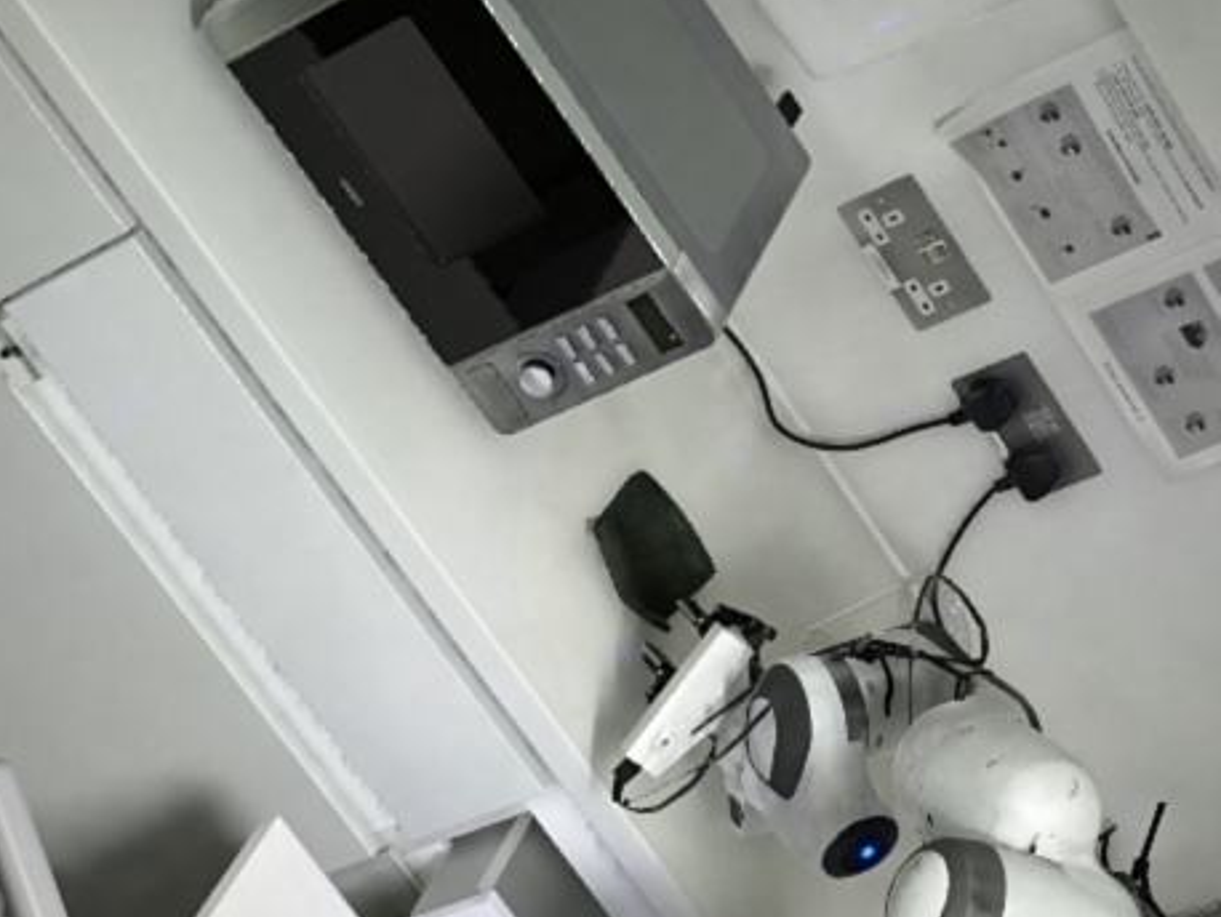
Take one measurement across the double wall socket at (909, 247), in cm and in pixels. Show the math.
Physical span ≈ 14.6 cm
Endpoints: (872, 189), (955, 317)
Span in the image = √((955 - 872)² + (317 - 189)²) = 153 px
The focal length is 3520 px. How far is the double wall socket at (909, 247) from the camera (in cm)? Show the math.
Depth = focal length × physical span / span in the image = 3520 × 14.6 / 153 = 335.9 cm
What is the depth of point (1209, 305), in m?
3.174
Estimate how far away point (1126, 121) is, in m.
3.096
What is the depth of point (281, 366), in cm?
283.8
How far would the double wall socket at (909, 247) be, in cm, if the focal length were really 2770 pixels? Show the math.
Depth = focal length × physical span / span in the image = 2770 × 14.6 / 153 = 264.3 cm
